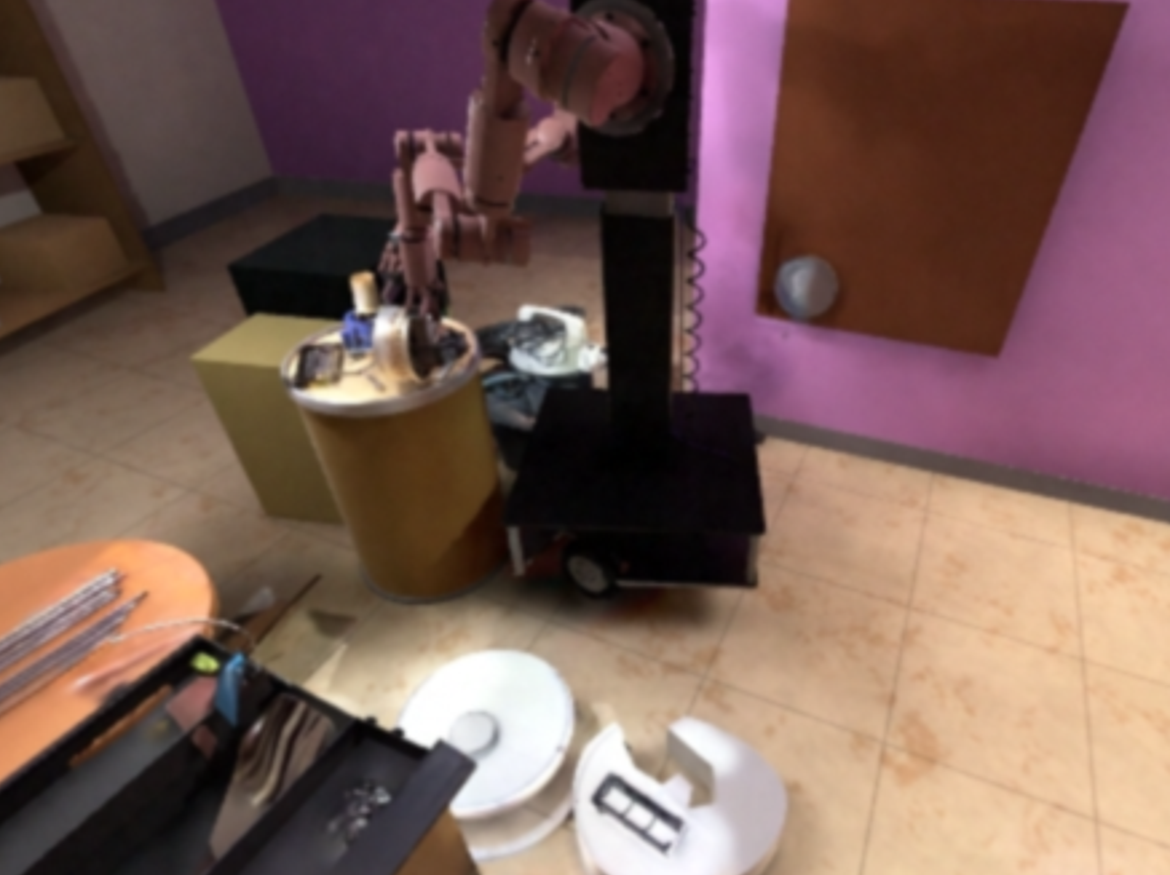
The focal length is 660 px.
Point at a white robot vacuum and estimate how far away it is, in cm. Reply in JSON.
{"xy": [737, 828], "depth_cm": 114.7}
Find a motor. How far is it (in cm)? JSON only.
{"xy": [429, 354], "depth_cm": 127.5}
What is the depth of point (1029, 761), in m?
1.357
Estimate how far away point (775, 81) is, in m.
1.620
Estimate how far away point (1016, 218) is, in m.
1.615
